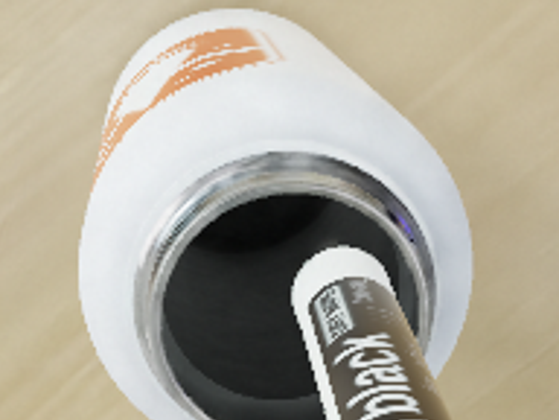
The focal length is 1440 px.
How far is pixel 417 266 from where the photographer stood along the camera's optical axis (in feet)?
0.96

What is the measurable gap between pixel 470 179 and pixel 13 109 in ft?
0.55

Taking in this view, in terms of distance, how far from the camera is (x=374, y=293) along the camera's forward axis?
0.24 metres

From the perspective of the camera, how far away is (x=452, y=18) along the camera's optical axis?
1.686 feet

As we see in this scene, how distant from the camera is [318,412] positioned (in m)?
0.31

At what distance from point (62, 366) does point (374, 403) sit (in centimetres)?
34.7

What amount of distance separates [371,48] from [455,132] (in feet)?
0.14

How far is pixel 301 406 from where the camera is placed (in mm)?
318

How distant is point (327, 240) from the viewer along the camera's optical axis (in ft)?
1.57

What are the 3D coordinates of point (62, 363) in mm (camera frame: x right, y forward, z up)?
(-81, 529, -57)

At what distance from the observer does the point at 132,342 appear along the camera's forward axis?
1.006 feet

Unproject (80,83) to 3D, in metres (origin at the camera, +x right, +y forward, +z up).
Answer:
(-0.071, 0.508, 0.045)

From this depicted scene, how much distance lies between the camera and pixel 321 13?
50.9cm

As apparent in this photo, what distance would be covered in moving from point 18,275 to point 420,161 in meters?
0.24

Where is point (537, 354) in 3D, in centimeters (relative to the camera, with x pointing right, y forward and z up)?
(9.7, 54.4, -5.4)

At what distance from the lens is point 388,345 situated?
0.22 meters
